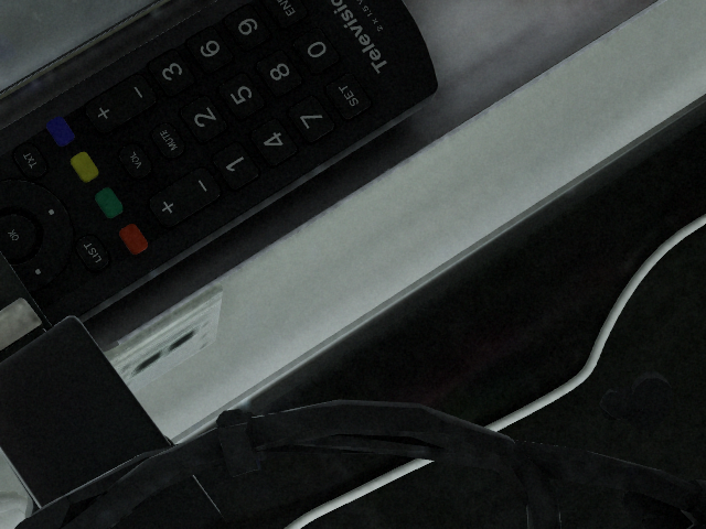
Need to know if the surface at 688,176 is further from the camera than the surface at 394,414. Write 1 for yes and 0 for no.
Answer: 1
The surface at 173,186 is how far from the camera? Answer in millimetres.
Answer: It's roughly 478 mm from the lens.
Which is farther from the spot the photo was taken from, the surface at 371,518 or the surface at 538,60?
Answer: The surface at 371,518 is deeper.
